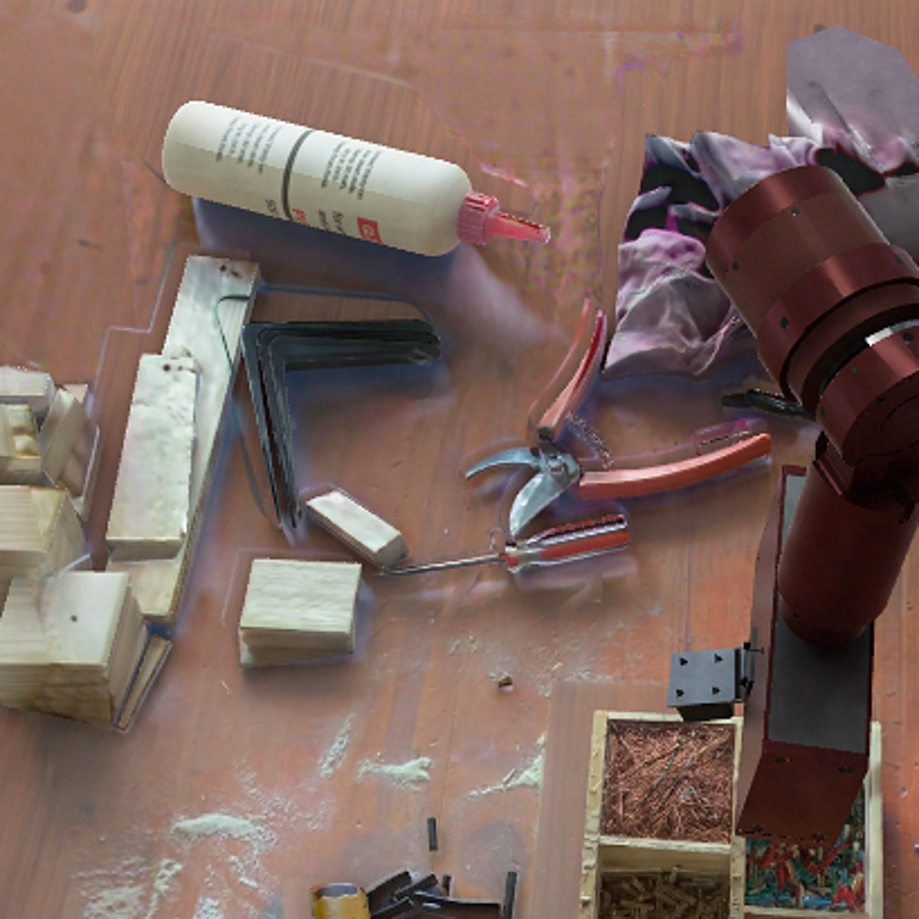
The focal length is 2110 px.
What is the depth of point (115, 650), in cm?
111.7
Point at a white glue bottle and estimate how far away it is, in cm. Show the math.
Pixel: (268, 183)
Edges: (164, 140), (458, 214)
Size in pixels = sqrt((458 - 164)**2 + (214 - 140)**2) = 303 px
Physical size ~ 19.0 cm
Depth = focal length * physical size / size in pixels = 2110 * 19.0 / 303 = 132.3 cm
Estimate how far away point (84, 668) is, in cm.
110.5
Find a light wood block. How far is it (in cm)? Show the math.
Pixel: (313, 625)
Edges: (243, 613), (356, 613)
Size in pixels = 356 - 243 = 113 px
Physical size ~ 6.1 cm
Depth = focal length * physical size / size in pixels = 2110 * 6.1 / 113 = 113.9 cm
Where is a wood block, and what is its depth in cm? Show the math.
Pixel: (61, 632)
Edges: (54, 716), (83, 573)
Size in pixels = sqrt((83 - 54)**2 + (716 - 573)**2) = 146 px
Physical size ~ 7.8 cm
Depth = focal length * physical size / size in pixels = 2110 * 7.8 / 146 = 112.7 cm
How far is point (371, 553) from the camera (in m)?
1.167
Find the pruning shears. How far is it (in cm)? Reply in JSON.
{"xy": [565, 468], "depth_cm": 118.9}
